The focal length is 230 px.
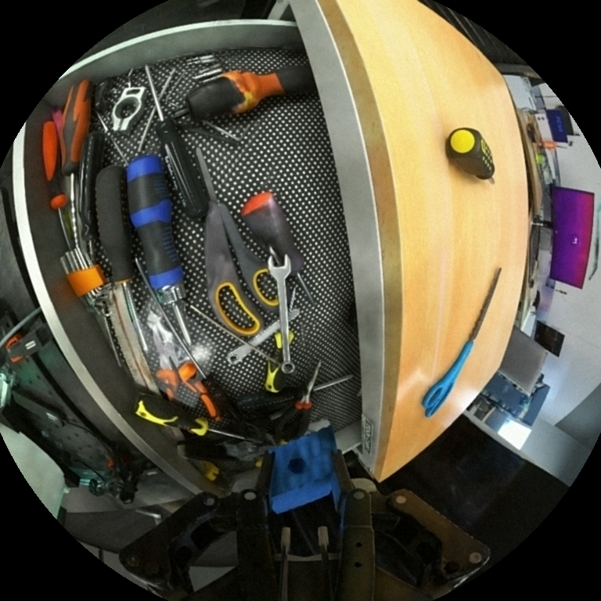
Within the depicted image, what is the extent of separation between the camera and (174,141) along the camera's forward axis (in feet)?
0.45

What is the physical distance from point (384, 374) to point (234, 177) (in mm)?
237

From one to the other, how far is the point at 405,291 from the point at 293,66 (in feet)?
0.78

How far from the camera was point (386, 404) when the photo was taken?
0.686 feet

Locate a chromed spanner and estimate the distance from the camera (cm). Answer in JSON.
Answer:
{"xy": [283, 273], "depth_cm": 20.9}

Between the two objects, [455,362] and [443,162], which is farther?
[455,362]

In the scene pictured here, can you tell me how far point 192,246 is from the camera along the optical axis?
0.19 meters

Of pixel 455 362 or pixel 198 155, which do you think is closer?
pixel 198 155

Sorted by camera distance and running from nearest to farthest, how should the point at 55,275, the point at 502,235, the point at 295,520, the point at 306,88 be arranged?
the point at 55,275
the point at 306,88
the point at 502,235
the point at 295,520

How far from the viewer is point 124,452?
0.22 metres

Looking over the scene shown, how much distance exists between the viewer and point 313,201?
22.5 centimetres

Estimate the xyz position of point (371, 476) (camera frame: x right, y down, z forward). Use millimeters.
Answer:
(310, 770, 748)

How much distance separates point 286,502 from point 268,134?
0.995ft

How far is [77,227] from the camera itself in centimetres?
12.6

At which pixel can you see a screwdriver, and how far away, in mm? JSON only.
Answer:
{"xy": [265, 227], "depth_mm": 189}

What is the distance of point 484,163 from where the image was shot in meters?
0.11

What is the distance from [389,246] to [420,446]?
0.38 meters

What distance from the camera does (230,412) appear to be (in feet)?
0.80

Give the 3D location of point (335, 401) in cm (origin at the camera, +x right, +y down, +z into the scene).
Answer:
(5.6, 16.4, 33.8)
